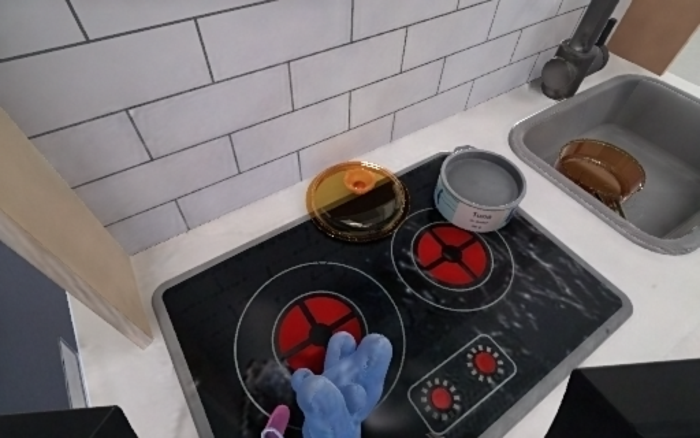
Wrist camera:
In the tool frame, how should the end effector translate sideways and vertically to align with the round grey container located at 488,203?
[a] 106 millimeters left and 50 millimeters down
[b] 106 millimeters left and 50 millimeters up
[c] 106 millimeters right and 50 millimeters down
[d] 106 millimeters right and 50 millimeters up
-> [d] 106 millimeters right and 50 millimeters up
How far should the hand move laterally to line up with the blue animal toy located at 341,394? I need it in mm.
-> 7 millimeters left
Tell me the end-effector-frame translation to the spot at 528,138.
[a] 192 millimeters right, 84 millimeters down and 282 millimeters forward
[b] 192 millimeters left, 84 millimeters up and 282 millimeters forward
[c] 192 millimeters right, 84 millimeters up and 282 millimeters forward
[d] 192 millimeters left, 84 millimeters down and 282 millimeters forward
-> [c] 192 millimeters right, 84 millimeters up and 282 millimeters forward
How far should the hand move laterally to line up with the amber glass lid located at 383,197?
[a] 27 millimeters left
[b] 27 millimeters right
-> [b] 27 millimeters right
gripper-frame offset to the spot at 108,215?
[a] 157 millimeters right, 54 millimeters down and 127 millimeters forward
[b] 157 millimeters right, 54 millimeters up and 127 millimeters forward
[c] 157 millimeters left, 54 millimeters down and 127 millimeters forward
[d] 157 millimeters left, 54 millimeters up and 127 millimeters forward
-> [d] 157 millimeters left, 54 millimeters up and 127 millimeters forward
